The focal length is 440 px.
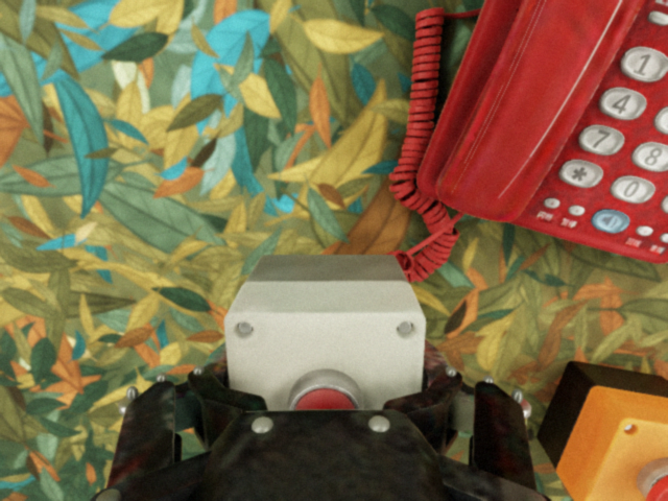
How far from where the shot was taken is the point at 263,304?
0.171m

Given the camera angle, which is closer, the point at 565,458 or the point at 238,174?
the point at 238,174

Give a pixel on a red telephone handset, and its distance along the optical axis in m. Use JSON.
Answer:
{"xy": [518, 133], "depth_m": 0.193}

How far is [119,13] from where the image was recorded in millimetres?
242

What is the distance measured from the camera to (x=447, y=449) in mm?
164

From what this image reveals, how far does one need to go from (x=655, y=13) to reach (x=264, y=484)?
248mm

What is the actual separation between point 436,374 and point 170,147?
7.80 inches

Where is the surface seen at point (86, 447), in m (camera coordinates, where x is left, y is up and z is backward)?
(0.184, -0.146, -0.328)

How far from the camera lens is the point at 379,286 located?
188 mm

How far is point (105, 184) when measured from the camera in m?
0.269

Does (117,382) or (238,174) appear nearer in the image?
(238,174)

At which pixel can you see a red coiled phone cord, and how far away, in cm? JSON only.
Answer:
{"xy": [414, 199], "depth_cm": 25.6}

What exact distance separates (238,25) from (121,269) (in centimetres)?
16.7

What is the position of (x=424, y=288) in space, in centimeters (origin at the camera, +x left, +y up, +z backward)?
(-6.0, -2.5, -29.1)

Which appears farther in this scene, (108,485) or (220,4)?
(220,4)

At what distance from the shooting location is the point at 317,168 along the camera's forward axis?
265 millimetres

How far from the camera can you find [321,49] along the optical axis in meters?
0.247

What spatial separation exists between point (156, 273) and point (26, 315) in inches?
3.70

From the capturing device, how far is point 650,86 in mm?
213
